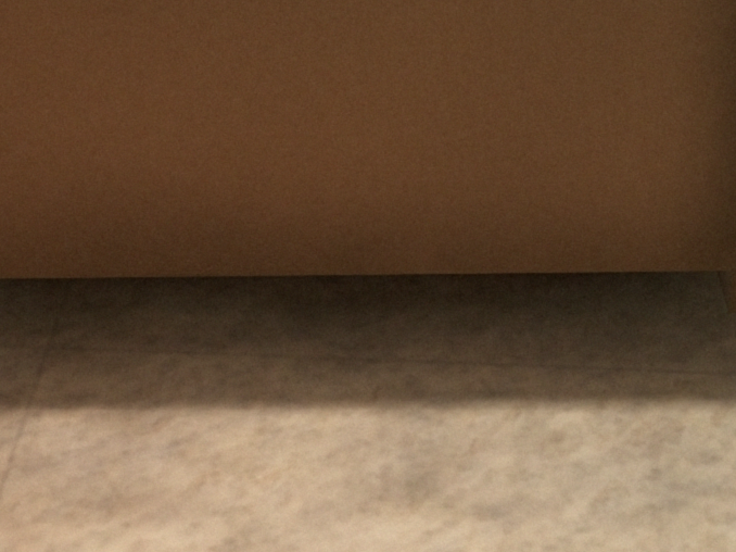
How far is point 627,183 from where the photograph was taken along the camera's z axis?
3051mm

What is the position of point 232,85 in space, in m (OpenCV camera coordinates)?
(-0.181, -0.256, 2.958)

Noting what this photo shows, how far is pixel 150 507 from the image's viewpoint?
2.768m

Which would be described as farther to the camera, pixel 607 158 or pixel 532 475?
pixel 607 158

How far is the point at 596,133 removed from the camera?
3010 millimetres

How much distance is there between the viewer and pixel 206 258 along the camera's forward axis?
3.094m

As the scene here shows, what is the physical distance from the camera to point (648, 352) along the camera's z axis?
3.083m

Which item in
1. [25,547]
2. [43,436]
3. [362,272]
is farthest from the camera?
[362,272]

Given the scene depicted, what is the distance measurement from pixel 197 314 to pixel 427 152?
42.0 centimetres

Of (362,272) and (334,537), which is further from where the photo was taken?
(362,272)

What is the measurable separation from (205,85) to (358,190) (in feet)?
0.862

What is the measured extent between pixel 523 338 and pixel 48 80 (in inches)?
29.68

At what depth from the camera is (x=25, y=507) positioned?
2766 millimetres

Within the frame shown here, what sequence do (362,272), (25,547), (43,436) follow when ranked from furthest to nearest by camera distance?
(362,272), (43,436), (25,547)

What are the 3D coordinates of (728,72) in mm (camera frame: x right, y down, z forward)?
(483, -272, 2969)

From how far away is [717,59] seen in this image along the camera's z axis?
295.9 cm

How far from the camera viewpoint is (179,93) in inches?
116.62

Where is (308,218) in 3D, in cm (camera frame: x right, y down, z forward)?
(-8.2, -7.9, 306.6)

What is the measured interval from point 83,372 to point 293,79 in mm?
498

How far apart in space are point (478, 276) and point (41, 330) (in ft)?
2.113

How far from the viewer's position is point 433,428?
2.921 m

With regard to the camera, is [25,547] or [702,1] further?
[702,1]

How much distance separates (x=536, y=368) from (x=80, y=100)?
723mm
